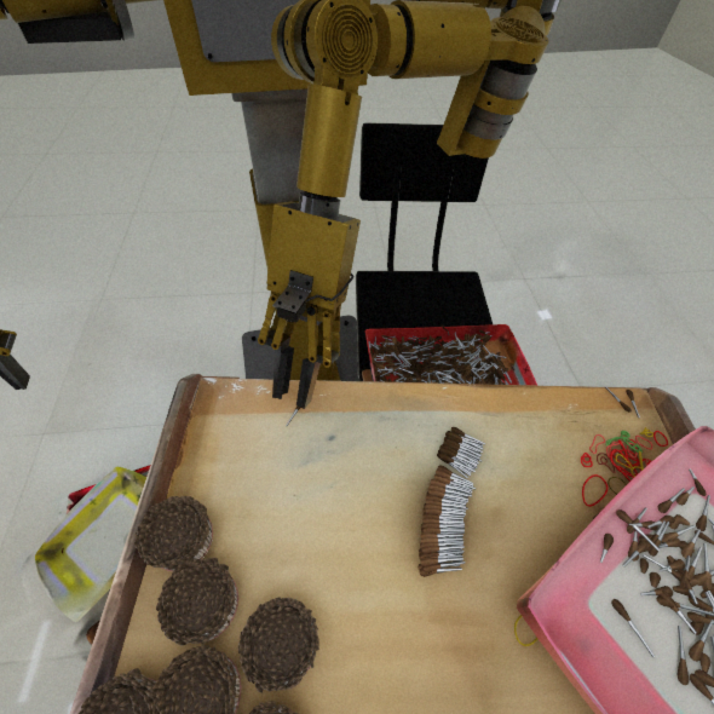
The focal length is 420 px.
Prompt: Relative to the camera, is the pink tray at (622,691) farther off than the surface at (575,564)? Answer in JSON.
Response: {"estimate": false}

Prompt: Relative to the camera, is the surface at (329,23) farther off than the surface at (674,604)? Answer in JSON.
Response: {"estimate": false}

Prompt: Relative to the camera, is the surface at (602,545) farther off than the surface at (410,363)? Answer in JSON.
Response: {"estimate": false}

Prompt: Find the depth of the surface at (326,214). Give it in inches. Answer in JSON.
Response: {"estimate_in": 16.5}

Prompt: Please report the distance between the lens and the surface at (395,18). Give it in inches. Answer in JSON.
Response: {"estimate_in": 15.5}

